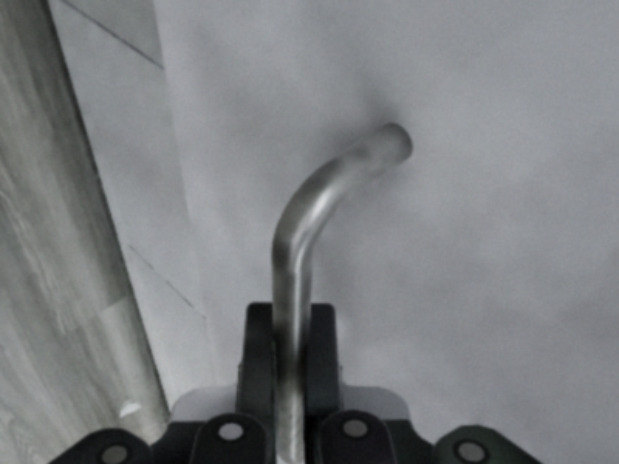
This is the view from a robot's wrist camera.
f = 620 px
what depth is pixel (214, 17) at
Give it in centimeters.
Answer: 14.0
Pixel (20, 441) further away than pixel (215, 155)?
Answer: yes
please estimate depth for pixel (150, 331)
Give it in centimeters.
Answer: 115.5
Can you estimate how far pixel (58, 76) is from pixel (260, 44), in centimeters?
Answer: 85.7
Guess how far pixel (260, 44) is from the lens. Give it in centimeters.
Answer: 13.2
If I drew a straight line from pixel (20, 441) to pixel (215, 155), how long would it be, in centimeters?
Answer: 132.3
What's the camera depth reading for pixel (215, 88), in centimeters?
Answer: 15.5
